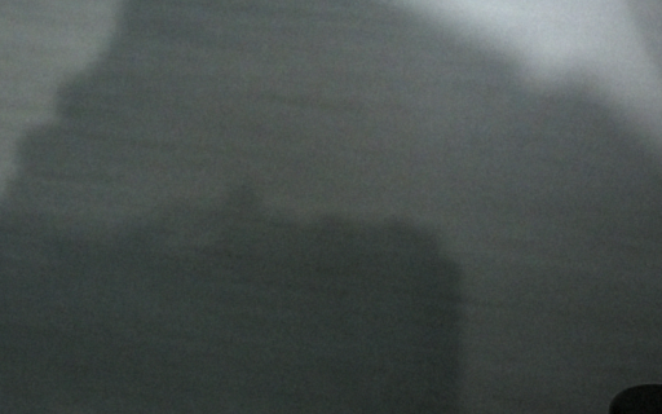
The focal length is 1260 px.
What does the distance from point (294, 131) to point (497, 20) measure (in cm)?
4.0

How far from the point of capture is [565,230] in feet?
0.697

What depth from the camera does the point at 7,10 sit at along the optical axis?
227 millimetres

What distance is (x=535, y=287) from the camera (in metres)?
0.216

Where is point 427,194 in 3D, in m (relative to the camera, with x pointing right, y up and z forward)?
(0.017, 0.002, 0.217)

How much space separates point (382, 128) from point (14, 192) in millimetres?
72

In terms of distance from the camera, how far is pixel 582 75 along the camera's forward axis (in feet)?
0.675

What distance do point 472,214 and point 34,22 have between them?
0.282ft

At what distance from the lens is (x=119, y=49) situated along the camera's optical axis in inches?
8.80

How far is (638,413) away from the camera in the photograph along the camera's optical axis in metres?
0.158

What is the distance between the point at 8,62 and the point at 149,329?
0.056m

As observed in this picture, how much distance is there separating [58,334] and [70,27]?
0.193ft

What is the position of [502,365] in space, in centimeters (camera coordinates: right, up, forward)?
(3.0, -2.7, 22.1)

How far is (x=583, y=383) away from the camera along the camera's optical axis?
0.218 meters

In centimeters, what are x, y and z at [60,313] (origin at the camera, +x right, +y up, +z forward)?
(-5.2, -2.0, 23.9)

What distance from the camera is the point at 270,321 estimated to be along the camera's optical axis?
0.229 metres

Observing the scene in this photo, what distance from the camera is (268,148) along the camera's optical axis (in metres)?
0.221
